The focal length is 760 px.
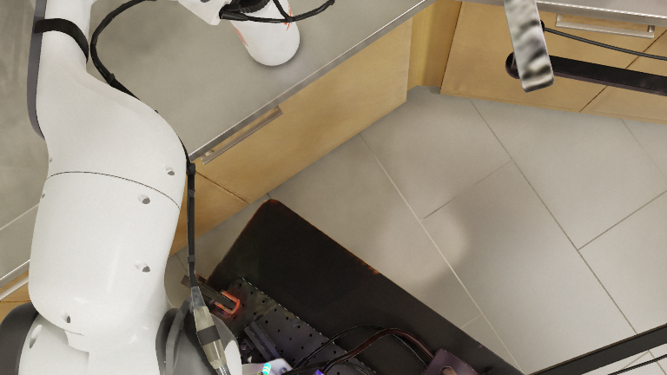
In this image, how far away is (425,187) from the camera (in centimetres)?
205.1

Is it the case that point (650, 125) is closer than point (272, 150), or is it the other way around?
point (272, 150)

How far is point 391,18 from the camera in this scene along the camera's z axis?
1.269m

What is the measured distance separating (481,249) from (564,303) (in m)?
0.252

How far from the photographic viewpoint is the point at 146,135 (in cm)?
60.7

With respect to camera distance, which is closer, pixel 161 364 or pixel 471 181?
pixel 161 364

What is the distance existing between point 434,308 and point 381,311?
0.717 metres

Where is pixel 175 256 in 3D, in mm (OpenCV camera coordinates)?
(-430, 188, 2078)

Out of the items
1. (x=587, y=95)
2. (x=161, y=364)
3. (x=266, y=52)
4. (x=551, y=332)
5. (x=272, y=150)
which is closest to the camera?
(x=161, y=364)

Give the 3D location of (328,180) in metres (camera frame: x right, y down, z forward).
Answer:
(-0.013, -0.020, 2.074)

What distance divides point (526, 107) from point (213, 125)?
1.077m

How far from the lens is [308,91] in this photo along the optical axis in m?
1.446

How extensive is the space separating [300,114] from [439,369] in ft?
1.907

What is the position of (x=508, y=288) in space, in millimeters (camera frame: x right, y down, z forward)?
(459, 265, 2000)

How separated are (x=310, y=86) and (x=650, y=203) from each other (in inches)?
42.25

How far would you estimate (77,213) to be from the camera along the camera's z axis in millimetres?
572

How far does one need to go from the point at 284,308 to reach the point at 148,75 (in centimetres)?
46.1

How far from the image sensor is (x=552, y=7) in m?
1.263

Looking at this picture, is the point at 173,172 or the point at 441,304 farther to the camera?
the point at 441,304

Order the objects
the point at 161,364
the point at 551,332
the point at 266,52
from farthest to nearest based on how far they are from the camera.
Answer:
1. the point at 551,332
2. the point at 266,52
3. the point at 161,364

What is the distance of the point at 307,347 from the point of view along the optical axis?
130.9 centimetres

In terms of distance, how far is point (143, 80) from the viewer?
128.7 centimetres

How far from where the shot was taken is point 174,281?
2.069 m
